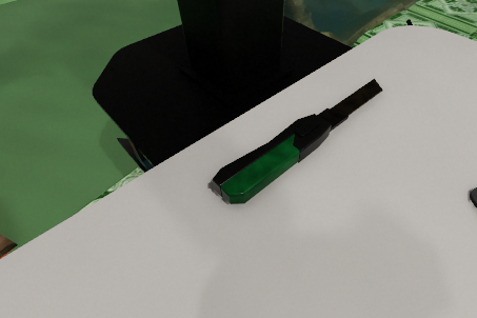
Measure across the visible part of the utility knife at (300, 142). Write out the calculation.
True span ≈ 3.9 cm
Edge pixels: (288, 126), (309, 153)
Span in the image = sqrt((309 - 288)^2 + (153 - 126)^2) = 34 px
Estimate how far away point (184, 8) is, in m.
0.49
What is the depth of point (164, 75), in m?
0.60
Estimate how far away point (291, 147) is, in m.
0.31
